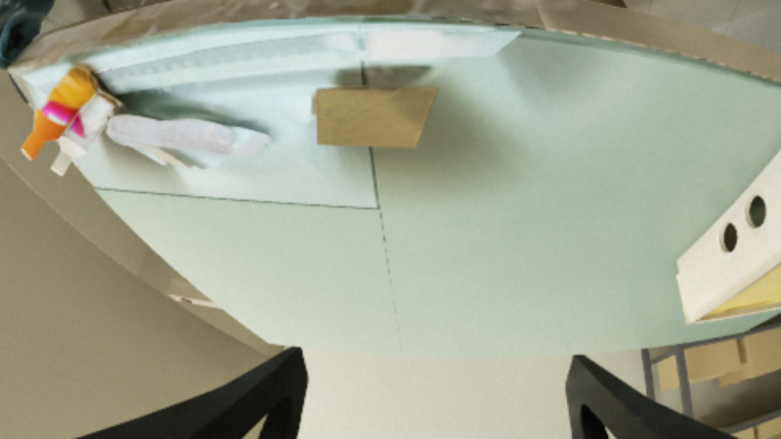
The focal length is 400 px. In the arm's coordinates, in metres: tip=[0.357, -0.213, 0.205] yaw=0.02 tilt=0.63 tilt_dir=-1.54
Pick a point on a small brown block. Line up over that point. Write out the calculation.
Small brown block: pixel (393, 122)
Where the gripper would land: (443, 73)
Offset right in the image ~ -0.026 m
Offset up in the image ~ -0.032 m
Image right, in the arm's axes = (cos(yaw), sin(yaw)) = (cos(0.02), sin(0.02)) = (1.000, 0.020)
Image up, in the arm's axes = (-sin(yaw), cos(yaw)) = (-0.020, 1.000)
Move = offset right * image right + offset up * image up = -0.026 * (1.000, 0.020) + (-0.032) * (-0.020, 1.000) = (-0.025, -0.033) m
Goal = tip + move = (0.357, -0.213) + (-0.025, -0.033) = (0.332, -0.246) m
Length of the move = sqrt((-0.025)**2 + (-0.033)**2) = 0.041 m
Lined up before moving (within 0.02 m)? 0.041 >= 0.02, so no
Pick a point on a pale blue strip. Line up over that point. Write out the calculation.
Pale blue strip: pixel (331, 49)
Where the gripper would land: (443, 73)
Offset right in the image ~ -0.051 m
Offset up in the image ~ 0.015 m
Image right, in the arm's axes = (cos(yaw), sin(yaw)) = (cos(0.02), sin(0.02)) = (1.000, 0.020)
Image up, in the arm's axes = (-sin(yaw), cos(yaw)) = (-0.020, 1.000)
Move = offset right * image right + offset up * image up = -0.051 * (1.000, 0.020) + 0.015 * (-0.020, 1.000) = (-0.051, 0.014) m
Goal = tip + move = (0.357, -0.213) + (-0.051, 0.014) = (0.306, -0.199) m
Length of the move = sqrt((-0.051)**2 + 0.014**2) = 0.053 m
Lined up before moving (within 0.02 m)? 0.053 >= 0.02, so no
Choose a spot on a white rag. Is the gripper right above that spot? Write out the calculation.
White rag: pixel (240, 138)
Where the gripper would land: (443, 73)
Offset right in the image ~ -0.116 m
Offset up in the image ~ -0.036 m
Image right, in the arm's axes = (cos(yaw), sin(yaw)) = (cos(0.02), sin(0.02)) = (1.000, 0.020)
Image up, in the arm's axes = (-sin(yaw), cos(yaw)) = (-0.020, 1.000)
Move = offset right * image right + offset up * image up = -0.116 * (1.000, 0.020) + (-0.036) * (-0.020, 1.000) = (-0.115, -0.038) m
Goal = tip + move = (0.357, -0.213) + (-0.115, -0.038) = (0.242, -0.251) m
Length of the move = sqrt((-0.115)**2 + (-0.038)**2) = 0.121 m
Lined up (within 0.02 m)? 0.121 >= 0.02, so no
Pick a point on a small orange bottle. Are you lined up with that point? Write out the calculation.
Small orange bottle: pixel (80, 86)
Where the gripper would land: (443, 73)
Offset right in the image ~ -0.215 m
Offset up in the image ~ 0.019 m (measured parallel to the ground, though from here the point appears below the landing spot)
Image right, in the arm's axes = (cos(yaw), sin(yaw)) = (cos(0.02), sin(0.02)) = (1.000, 0.020)
Image up, in the arm's axes = (-sin(yaw), cos(yaw)) = (-0.020, 1.000)
Move = offset right * image right + offset up * image up = -0.215 * (1.000, 0.020) + 0.019 * (-0.020, 1.000) = (-0.215, 0.015) m
Goal = tip + move = (0.357, -0.213) + (-0.215, 0.015) = (0.142, -0.198) m
Length of the move = sqrt((-0.215)**2 + 0.015**2) = 0.216 m
Lined up (within 0.02 m)? 0.216 >= 0.02, so no
